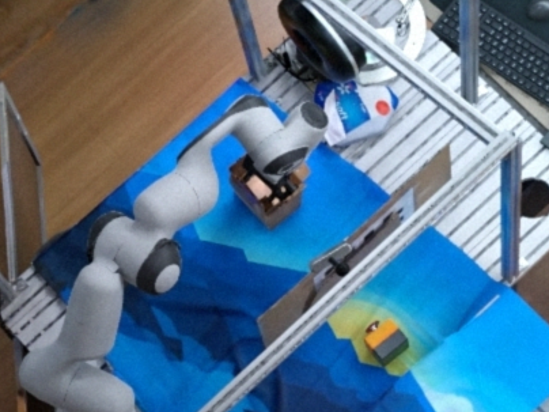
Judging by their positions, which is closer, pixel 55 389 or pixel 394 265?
pixel 55 389

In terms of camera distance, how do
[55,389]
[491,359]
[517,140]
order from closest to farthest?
[517,140], [55,389], [491,359]

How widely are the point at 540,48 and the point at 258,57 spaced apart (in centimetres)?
65.7

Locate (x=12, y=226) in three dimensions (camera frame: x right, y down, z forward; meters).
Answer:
(-0.626, 0.049, 4.868)

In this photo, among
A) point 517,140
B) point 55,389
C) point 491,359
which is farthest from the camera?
point 491,359

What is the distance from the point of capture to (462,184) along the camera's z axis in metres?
3.734

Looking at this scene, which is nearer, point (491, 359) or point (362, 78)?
point (491, 359)

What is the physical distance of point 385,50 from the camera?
3927 mm

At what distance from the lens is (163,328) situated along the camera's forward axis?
15.277 feet

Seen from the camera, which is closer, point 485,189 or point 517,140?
point 517,140

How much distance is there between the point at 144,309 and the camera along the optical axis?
467.6cm

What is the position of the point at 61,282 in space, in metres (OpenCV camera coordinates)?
(-0.492, 0.176, 4.710)

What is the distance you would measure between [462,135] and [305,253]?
1.504ft

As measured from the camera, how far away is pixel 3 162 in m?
4.923

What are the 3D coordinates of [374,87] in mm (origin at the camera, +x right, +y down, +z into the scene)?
(232, -275, 4748)

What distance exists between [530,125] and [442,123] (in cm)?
20.3

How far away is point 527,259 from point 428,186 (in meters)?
0.291

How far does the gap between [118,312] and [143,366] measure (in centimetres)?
52.1

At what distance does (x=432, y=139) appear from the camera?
4.736 metres

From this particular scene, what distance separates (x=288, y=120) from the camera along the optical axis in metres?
4.336

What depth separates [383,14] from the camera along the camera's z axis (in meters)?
4.849

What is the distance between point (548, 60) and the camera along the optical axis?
4.759 metres

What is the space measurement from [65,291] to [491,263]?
97.6 centimetres
